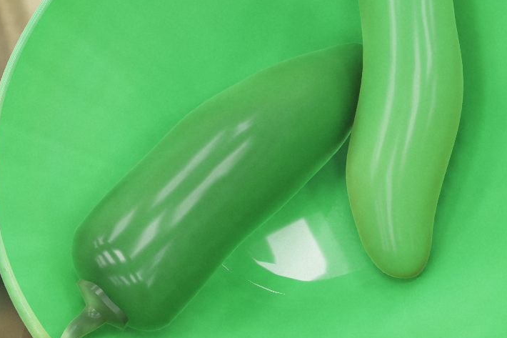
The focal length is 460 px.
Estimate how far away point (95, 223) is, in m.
0.107
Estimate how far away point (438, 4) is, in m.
0.122
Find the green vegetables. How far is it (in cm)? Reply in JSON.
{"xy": [143, 274], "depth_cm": 10.0}
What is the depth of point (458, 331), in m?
0.104
